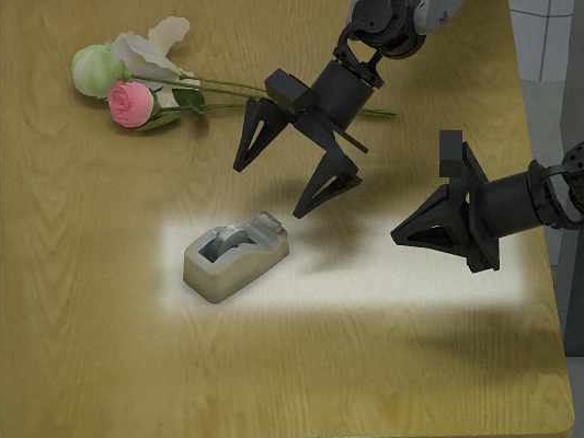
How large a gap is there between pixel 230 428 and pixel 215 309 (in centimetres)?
16.3

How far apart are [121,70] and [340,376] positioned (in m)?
0.471

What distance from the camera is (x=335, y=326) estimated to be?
2.951 meters

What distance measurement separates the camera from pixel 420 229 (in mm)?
2832

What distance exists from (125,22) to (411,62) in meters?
0.334

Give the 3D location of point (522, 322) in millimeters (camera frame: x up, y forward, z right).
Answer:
(-108, 2961, 241)

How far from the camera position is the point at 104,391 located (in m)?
2.881

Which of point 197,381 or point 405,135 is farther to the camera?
point 405,135

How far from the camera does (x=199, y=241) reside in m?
2.963

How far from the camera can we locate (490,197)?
9.172 ft

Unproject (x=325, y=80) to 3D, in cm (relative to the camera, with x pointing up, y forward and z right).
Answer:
(14.4, 294.6, 3.5)

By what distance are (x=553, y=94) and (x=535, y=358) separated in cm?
139.9

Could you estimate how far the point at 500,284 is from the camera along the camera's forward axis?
2.998 metres

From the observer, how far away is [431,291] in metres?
2.988

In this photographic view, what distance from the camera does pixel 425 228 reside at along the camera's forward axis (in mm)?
2827

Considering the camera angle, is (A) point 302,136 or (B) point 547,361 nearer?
(B) point 547,361

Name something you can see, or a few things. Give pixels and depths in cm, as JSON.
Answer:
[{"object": "grey tape dispenser", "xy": [219, 260], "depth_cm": 294.5}]
